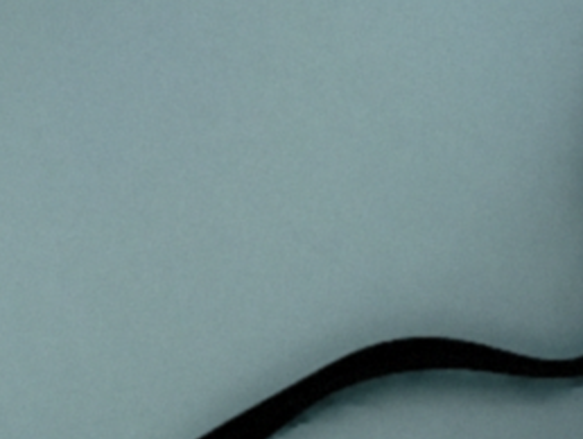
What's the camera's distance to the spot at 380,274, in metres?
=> 0.289 m.
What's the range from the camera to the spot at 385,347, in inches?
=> 10.5 in.
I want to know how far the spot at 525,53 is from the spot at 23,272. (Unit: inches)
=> 5.1 in.
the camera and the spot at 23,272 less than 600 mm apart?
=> Yes.
